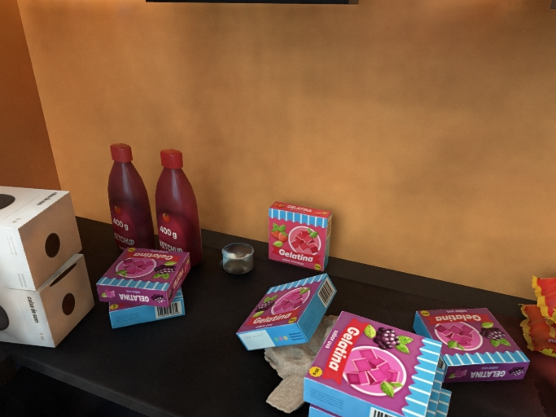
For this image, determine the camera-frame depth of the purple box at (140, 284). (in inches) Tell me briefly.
19.9 inches, roughly.
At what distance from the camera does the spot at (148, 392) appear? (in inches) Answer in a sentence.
Its depth is about 16.8 inches.
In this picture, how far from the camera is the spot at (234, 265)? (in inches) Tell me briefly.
Roughly 24.2 inches from the viewpoint.
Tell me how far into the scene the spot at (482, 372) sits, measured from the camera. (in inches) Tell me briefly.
Estimated at 17.4 inches.
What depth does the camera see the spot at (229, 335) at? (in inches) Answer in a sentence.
The depth is 19.9 inches.
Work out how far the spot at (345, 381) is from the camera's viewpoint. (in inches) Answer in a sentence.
I'd estimate 12.5 inches.
